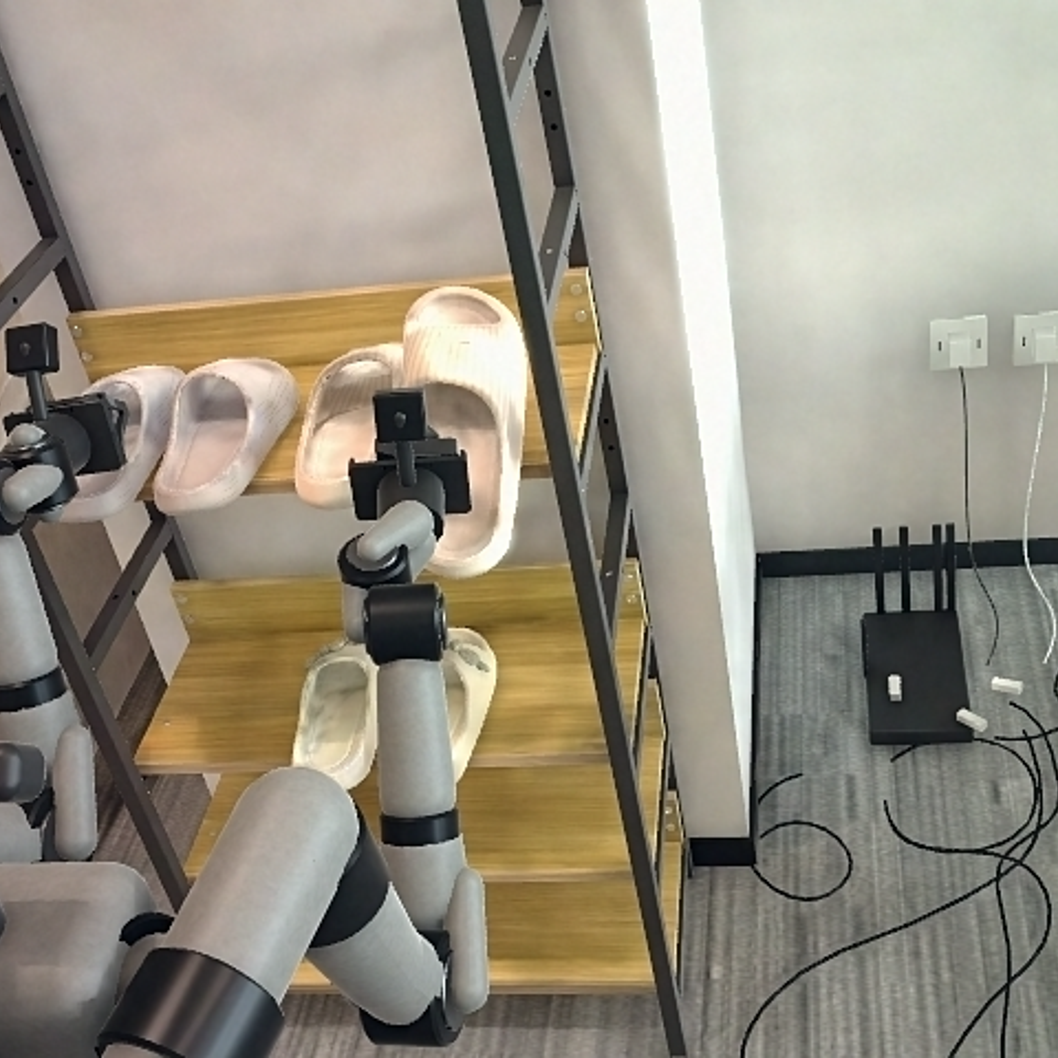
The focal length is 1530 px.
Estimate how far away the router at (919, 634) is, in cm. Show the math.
Real size ≈ 15.2 cm
Edges: (862, 640), (960, 631)
Size in pixels = sqrt((960 - 862)^2 + (640 - 631)^2) = 98 px
Depth = focal length * real size / size in pixels = 1530 * 15.2 / 98 = 237.3 cm
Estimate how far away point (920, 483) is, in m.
2.49
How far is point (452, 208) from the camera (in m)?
1.60
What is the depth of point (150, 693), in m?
2.64
